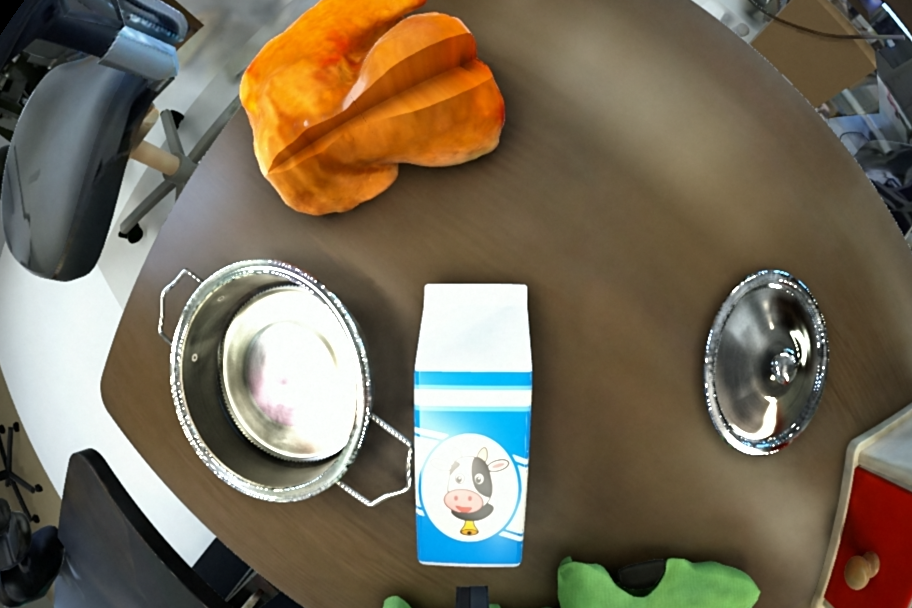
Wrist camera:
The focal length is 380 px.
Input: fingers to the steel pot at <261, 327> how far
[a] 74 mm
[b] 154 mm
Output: b
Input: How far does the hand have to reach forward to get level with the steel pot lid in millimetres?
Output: 26 mm
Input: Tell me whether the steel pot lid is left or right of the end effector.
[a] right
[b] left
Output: a
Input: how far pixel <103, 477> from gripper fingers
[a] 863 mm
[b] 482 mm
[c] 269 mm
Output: c
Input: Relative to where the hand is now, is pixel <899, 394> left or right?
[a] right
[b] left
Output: a
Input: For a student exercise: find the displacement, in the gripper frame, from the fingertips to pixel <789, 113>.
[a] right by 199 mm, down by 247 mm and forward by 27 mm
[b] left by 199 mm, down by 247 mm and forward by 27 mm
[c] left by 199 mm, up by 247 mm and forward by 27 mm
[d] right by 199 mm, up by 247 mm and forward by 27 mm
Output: d
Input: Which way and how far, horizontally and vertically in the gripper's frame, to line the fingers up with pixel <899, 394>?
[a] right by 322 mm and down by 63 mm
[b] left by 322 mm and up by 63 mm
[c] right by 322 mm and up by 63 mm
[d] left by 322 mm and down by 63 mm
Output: c
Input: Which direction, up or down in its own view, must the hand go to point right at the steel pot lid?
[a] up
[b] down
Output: a
